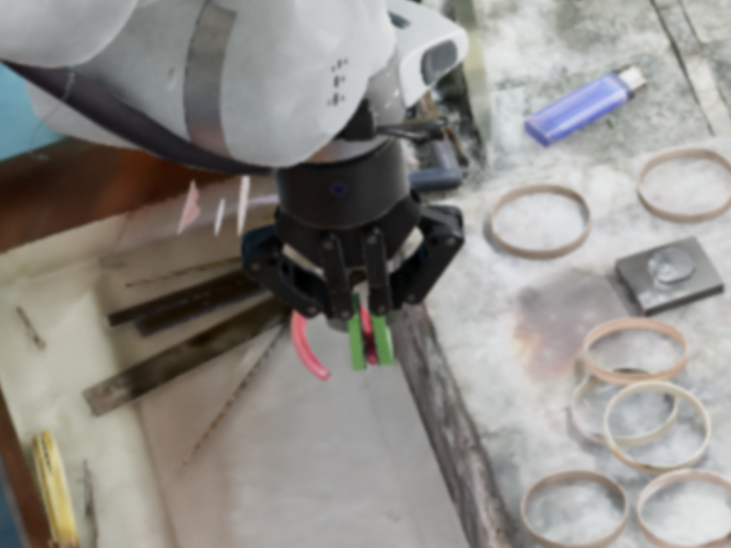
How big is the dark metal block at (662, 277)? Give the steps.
Actual size ≈ 5.3 cm
Endpoints: (627, 290), (709, 262)
Apparent size = √((709 - 627)² + (290 - 262)²) = 87 px
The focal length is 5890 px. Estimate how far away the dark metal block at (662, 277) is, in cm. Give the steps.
Depth = focal length × actual size / apparent size = 5890 × 5.3 / 87 = 358.8 cm
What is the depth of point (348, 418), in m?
3.707
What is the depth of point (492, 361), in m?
3.449
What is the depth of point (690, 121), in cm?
361.8
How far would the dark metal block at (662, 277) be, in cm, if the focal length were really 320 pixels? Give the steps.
Depth = focal length × actual size / apparent size = 320 × 5.3 / 87 = 19.5 cm
